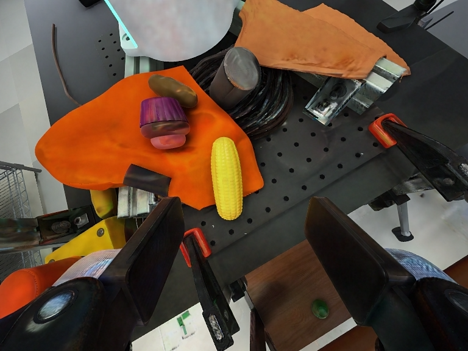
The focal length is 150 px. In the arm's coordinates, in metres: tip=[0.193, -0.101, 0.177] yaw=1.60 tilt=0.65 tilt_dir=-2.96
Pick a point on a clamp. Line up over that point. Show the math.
Clamp: at (447, 180)
Going straight down, the gripper lands at: (248, 211)
Error right in the picture: about 0.192 m
Error up in the picture: about 0.029 m
Picture right, in the arm's axes = (cos(yaw), sin(yaw)) = (cos(1.60), sin(1.60)) = (-0.029, 1.000)
Picture up, in the arm's axes = (-sin(yaw), cos(yaw)) = (-1.000, -0.029)
Move = error right * picture right + error up * picture up = 0.192 * (-0.029, 1.000) + 0.029 * (-1.000, -0.029) = (-0.035, 0.191) m
New position = tip + move = (0.193, -0.101) + (-0.035, 0.191) = (0.158, 0.090) m
Length of the move = sqrt((-0.035)^2 + 0.191^2) = 0.194 m
Lined up to begin with (within 0.02 m)? 0.194 >= 0.02, so no
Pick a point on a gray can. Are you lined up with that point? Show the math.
Gray can: at (232, 86)
Going straight down, the gripper lands at: (248, 211)
Error right in the picture: about -0.012 m
Error up in the picture: about 0.124 m
Picture right, in the arm's axes = (cos(yaw), sin(yaw)) = (cos(1.60), sin(1.60)) = (-0.029, 1.000)
Picture up, in the arm's axes = (-sin(yaw), cos(yaw)) = (-1.000, -0.029)
Move = error right * picture right + error up * picture up = -0.012 * (-0.029, 1.000) + 0.124 * (-1.000, -0.029) = (-0.124, -0.016) m
New position = tip + move = (0.193, -0.101) + (-0.124, -0.016) = (0.069, -0.117) m
Length of the move = sqrt((-0.124)^2 + (-0.016)^2) = 0.125 m
Lined up (within 0.02 m)? 0.125 >= 0.02, so no
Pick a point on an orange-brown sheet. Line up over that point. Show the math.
Orange-brown sheet: at (331, 32)
Going straight down, the gripper lands at: (248, 211)
Error right in the picture: about 0.100 m
Error up in the picture: about 0.199 m
Picture right, in the arm's axes = (cos(yaw), sin(yaw)) = (cos(1.60), sin(1.60)) = (-0.029, 1.000)
Picture up, in the arm's axes = (-sin(yaw), cos(yaw)) = (-1.000, -0.029)
Move = error right * picture right + error up * picture up = 0.100 * (-0.029, 1.000) + 0.199 * (-1.000, -0.029) = (-0.202, 0.094) m
New position = tip + move = (0.193, -0.101) + (-0.202, 0.094) = (-0.009, -0.007) m
Length of the move = sqrt((-0.202)^2 + 0.094^2) = 0.223 m
Lined up to begin with (within 0.02 m)? 0.223 >= 0.02, so no
